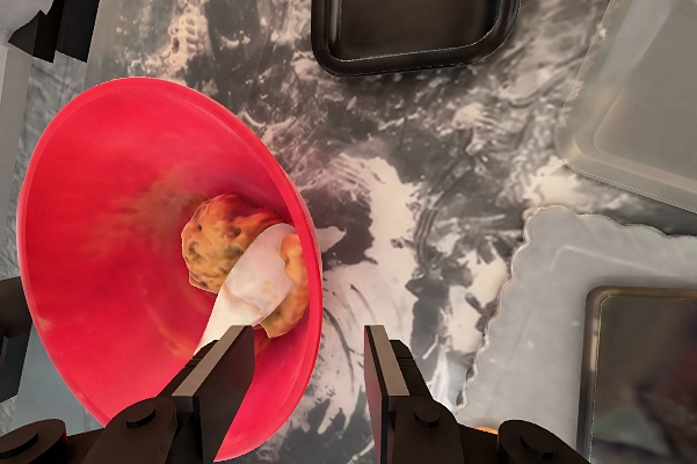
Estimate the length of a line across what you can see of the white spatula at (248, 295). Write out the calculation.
True size ≈ 4.3 cm
Edges: (226, 277), (270, 313)
Size in the image = sqrt((270 - 226)^2 + (313 - 277)^2) = 57 px
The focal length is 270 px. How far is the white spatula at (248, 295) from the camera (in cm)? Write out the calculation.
Distance = focal length * true size / size in the image = 270 * 4.3 / 57 = 20.4 cm
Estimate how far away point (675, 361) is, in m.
0.159
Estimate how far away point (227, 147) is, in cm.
21.6
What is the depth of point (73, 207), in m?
0.220
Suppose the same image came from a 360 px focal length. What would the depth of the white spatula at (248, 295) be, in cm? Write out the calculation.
Distance = focal length * true size / size in the image = 360 * 4.3 / 57 = 27.2 cm
